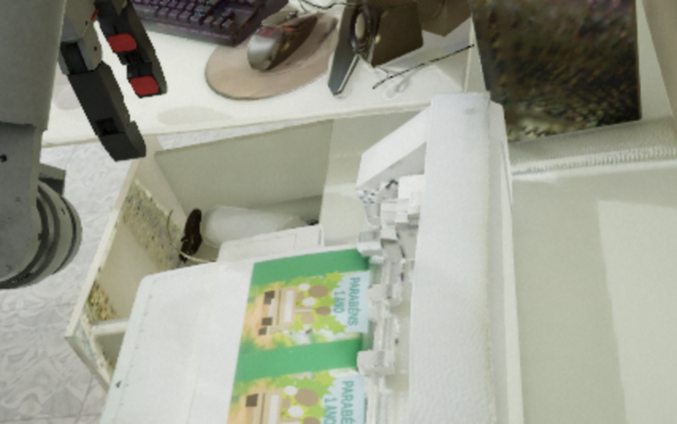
**Could you estimate how far pixel (403, 40) is from the camera?**
123.1 centimeters

**What is the distance between the white cutting plotter seen at (470, 292) and pixel (108, 127), measured point to point?**
52.2 centimeters

**is the white cutting plotter seen at (470, 292) more distant from the lens than pixel (108, 127)**
no

**Find the real distance, not the image one, between pixel (111, 307) and pixel (476, 105).**
56.6 centimeters

